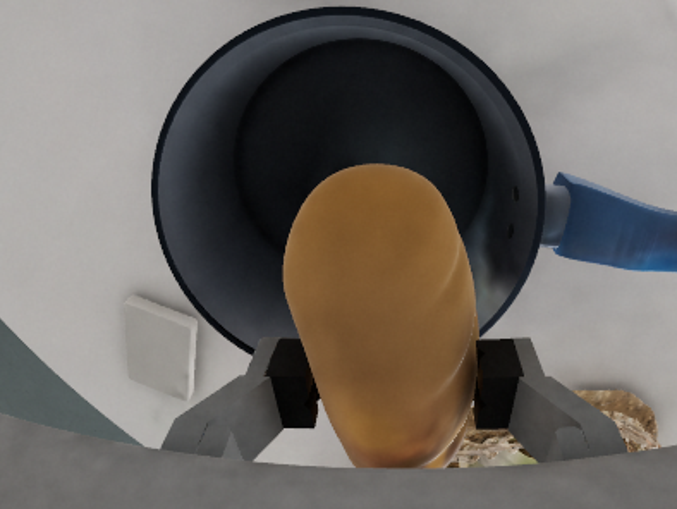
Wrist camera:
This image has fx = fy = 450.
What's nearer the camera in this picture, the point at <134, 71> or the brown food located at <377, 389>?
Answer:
the brown food located at <377, 389>
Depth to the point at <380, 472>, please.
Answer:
6.3 centimetres
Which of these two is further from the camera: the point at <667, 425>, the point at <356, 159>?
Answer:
the point at <667, 425>
